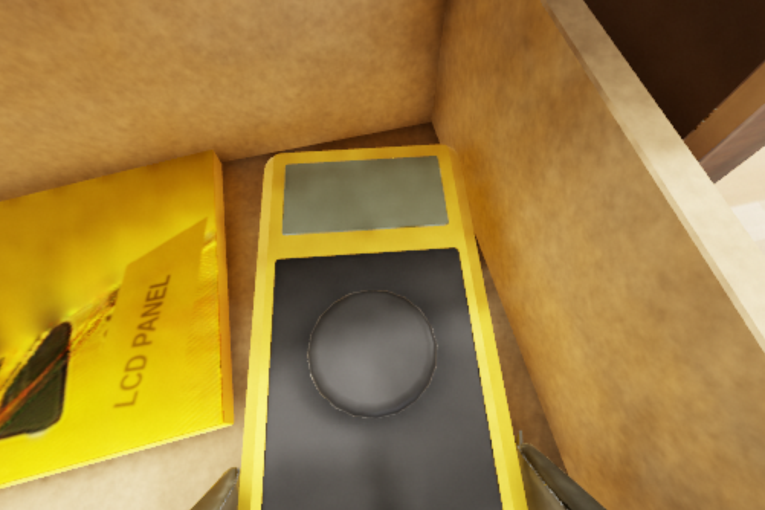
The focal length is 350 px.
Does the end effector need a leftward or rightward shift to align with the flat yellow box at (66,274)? left
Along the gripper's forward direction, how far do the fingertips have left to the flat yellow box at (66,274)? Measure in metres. 0.064 m
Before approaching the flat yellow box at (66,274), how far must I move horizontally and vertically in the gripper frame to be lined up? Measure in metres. left by 0.116 m, then up by 0.033 m
